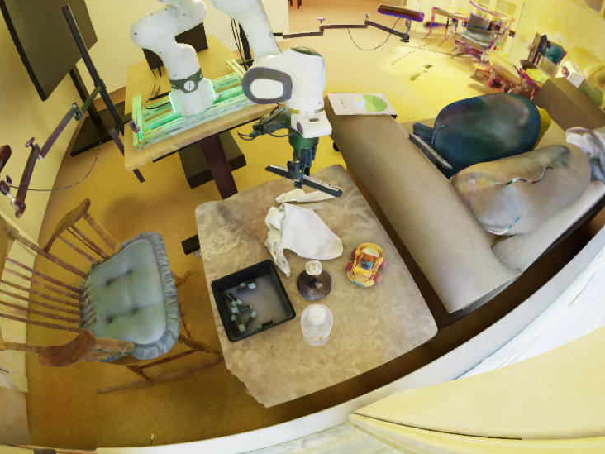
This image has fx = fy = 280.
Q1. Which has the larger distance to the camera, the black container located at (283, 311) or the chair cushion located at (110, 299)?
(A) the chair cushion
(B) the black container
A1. A

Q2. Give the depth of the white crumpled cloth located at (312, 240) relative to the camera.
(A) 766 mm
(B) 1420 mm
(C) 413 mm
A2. A

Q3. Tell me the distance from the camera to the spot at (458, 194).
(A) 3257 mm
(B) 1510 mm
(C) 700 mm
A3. C

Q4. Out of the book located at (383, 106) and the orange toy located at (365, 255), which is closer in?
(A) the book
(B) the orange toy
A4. B

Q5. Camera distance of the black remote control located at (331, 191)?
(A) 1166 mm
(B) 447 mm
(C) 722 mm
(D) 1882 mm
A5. C

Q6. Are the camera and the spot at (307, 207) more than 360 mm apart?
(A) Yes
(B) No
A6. A

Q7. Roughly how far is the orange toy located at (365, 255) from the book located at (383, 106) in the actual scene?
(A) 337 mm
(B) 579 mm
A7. B

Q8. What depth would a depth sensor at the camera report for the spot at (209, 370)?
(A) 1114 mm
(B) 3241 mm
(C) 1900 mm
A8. A

